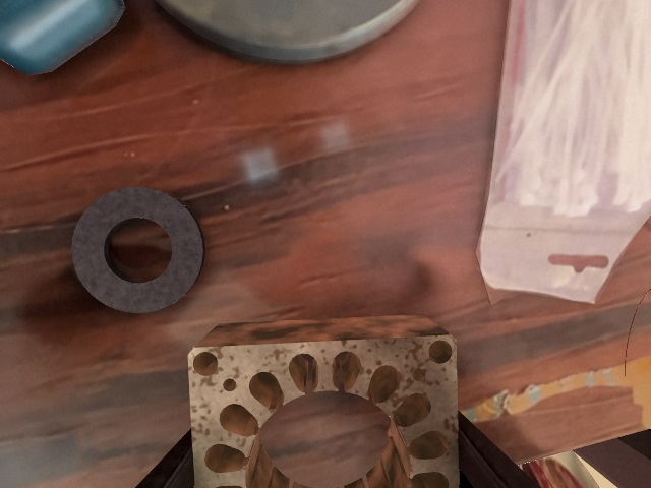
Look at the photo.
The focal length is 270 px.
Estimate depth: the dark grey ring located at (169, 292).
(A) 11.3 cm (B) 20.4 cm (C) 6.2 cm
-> A
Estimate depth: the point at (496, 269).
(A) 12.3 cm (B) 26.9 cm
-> A
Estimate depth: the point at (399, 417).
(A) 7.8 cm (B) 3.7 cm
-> A
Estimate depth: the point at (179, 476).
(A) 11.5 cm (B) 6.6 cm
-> B
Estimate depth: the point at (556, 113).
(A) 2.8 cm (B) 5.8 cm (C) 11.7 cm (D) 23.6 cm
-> C
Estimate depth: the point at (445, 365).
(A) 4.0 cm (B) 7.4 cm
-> B
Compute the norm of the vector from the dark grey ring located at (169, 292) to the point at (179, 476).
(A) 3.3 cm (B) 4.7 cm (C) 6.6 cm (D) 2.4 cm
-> C
